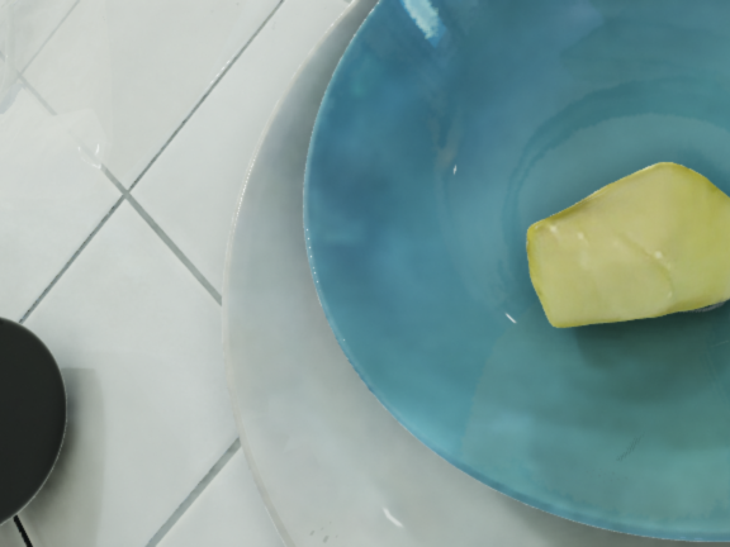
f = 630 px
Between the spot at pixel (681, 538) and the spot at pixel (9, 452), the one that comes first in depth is the spot at pixel (681, 538).
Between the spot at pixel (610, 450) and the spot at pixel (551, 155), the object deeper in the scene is the spot at pixel (551, 155).
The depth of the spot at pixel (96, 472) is 0.218 m.
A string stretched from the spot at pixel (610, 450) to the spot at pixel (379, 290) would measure 0.060 m.
